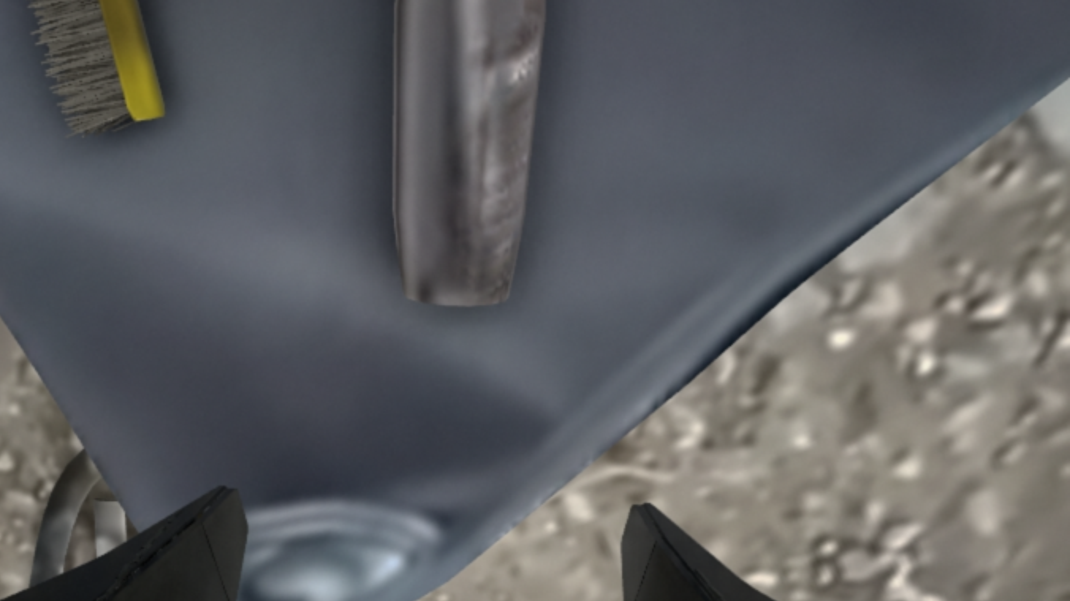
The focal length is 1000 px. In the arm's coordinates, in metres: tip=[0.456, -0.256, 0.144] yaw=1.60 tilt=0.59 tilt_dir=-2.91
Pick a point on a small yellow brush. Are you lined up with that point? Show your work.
Small yellow brush: at (86, 37)
Where the gripper would land: (499, 358)
Error right in the picture ≈ -0.090 m
Error up in the picture ≈ 0.064 m
Picture right, in the arm's axes = (cos(yaw), sin(yaw)) = (cos(1.60), sin(1.60)) = (-0.029, 1.000)
Picture up, in the arm's axes = (-sin(yaw), cos(yaw)) = (-1.000, -0.029)
Move = error right × picture right + error up × picture up = -0.090 × (-0.029, 1.000) + 0.064 × (-1.000, -0.029) = (-0.061, -0.092) m
New position = tip + move = (0.456, -0.256) + (-0.061, -0.092) = (0.395, -0.348) m
Length of the move = √((-0.061)² + (-0.092)²) = 0.110 m
Lined up (within 0.02 m)? 0.110 ≥ 0.02, so no
